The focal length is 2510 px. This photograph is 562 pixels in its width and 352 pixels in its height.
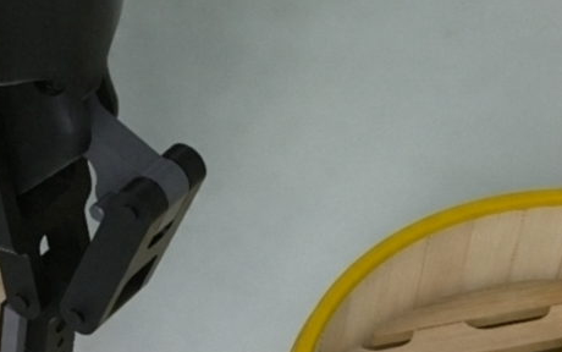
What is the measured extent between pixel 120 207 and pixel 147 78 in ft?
0.976

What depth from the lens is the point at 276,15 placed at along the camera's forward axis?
0.954m

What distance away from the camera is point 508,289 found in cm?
82.0

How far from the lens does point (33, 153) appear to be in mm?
635

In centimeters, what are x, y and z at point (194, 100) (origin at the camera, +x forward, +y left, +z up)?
(91.3, 3.1, 2.7)

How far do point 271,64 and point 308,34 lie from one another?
0.023 m

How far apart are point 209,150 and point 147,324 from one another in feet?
0.293

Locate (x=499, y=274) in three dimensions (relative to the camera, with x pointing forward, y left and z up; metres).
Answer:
(0.818, -0.071, -0.032)

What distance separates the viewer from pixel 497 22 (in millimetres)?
966

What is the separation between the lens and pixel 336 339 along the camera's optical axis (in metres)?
0.776

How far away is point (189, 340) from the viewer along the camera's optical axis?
0.826 m

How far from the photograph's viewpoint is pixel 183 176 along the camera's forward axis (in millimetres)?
630

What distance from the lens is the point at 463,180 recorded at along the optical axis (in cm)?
89.8

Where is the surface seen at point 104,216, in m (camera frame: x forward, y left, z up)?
(0.631, 0.044, -0.010)

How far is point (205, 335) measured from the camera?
0.829 meters
